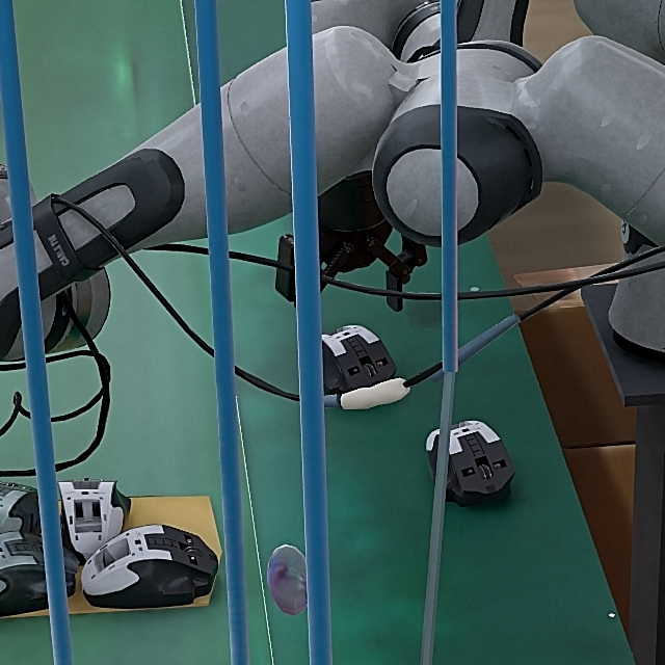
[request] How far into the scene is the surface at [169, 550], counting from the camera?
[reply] 2.20 m.
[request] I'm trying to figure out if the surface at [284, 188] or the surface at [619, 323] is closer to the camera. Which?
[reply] The surface at [284, 188].
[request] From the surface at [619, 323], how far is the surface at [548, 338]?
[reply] 0.88 m.
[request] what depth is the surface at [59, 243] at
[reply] 1.95 m.
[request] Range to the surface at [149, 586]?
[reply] 2.19 m.
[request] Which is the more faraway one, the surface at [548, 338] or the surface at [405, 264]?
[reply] The surface at [548, 338].
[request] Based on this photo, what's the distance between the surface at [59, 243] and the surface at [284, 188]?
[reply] 0.17 m.
